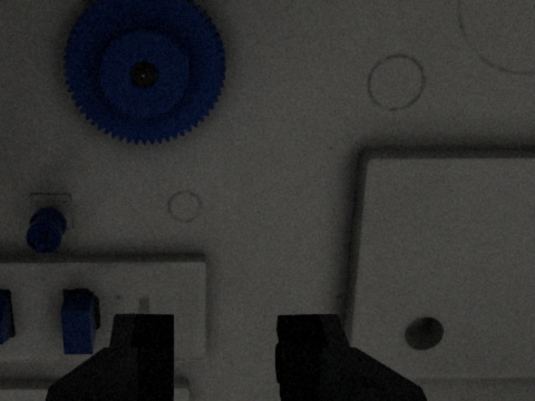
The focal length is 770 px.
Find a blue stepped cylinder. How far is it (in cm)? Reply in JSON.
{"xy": [47, 234], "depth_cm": 30.7}
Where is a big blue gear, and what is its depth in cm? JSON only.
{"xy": [151, 39], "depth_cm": 28.3}
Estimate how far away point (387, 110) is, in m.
0.315
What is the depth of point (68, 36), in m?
0.303
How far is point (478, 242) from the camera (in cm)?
32.2
